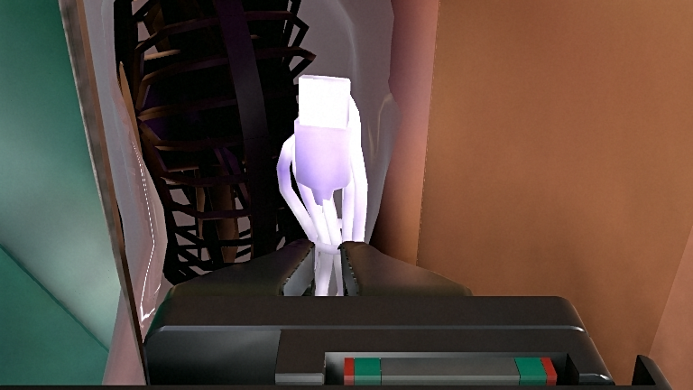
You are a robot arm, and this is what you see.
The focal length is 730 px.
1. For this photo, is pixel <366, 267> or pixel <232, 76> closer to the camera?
pixel <366, 267>
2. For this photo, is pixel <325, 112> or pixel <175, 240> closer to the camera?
pixel <325, 112>
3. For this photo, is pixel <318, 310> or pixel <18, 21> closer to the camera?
pixel <318, 310>
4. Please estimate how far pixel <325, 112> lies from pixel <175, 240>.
10.3 cm
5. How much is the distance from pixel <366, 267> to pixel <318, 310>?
3.0 cm
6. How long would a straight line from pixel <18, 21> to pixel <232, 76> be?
20.9 cm
